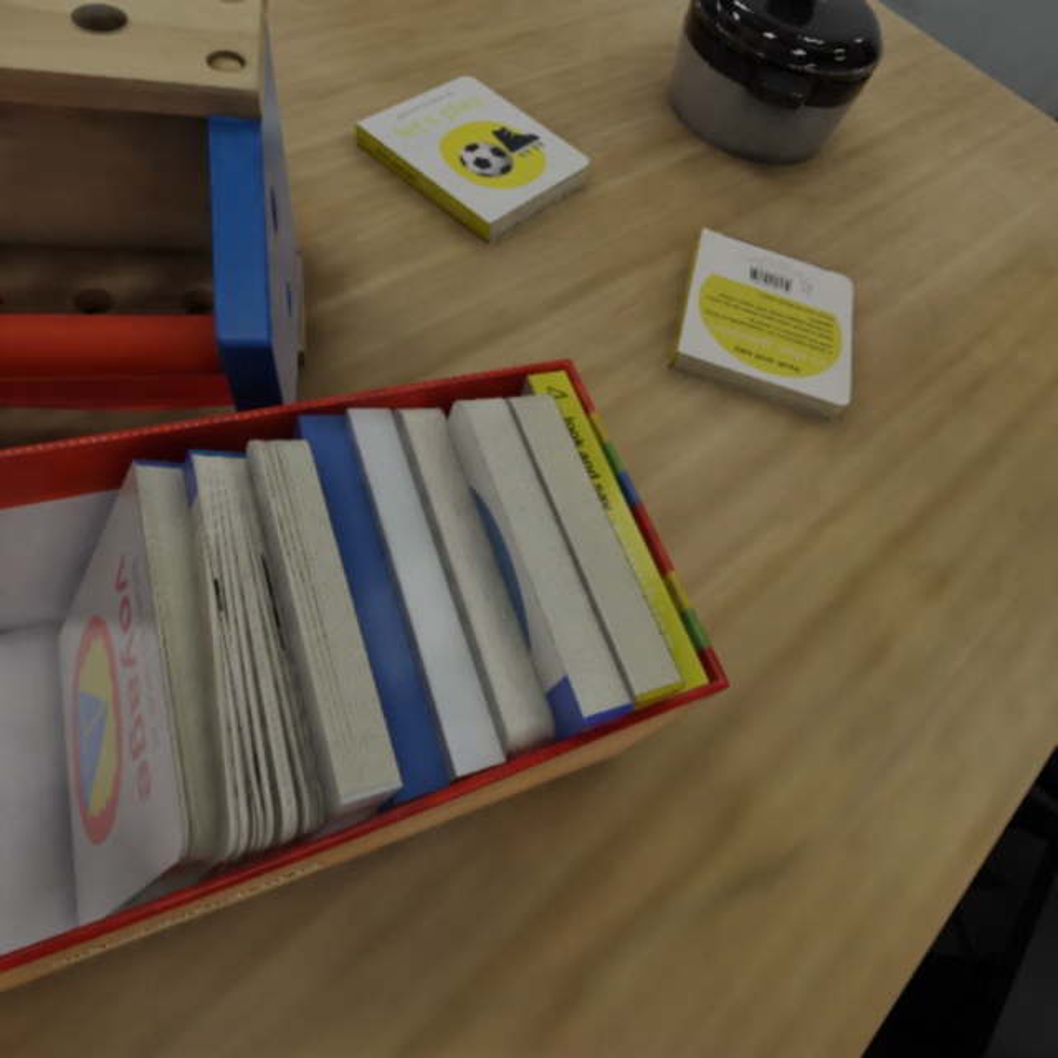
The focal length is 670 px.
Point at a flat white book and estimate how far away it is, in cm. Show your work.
Pixel: (731, 314)
Edges: (683, 296), (851, 352)
Apparent span = √((851 − 683)² + (352 − 296)²) = 177 px
Physical span ≈ 9.3 cm
Depth = focal length × physical span / apparent span = 670 × 9.3 / 177 = 35.2 cm
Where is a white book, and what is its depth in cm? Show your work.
Pixel: (450, 670)
Edges: (396, 597), (447, 583)
Apparent span = √((447 − 396)² + (597 − 583)²) = 53 px
Physical span ≈ 1.3 cm
Depth = focal length × physical span / apparent span = 670 × 1.3 / 53 = 16.4 cm
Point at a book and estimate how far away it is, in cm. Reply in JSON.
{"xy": [662, 681], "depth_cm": 15.0}
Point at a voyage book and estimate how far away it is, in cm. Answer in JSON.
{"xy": [119, 812], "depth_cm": 15.8}
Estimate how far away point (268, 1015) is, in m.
0.191
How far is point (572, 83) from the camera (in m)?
0.448
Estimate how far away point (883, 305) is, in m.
0.396
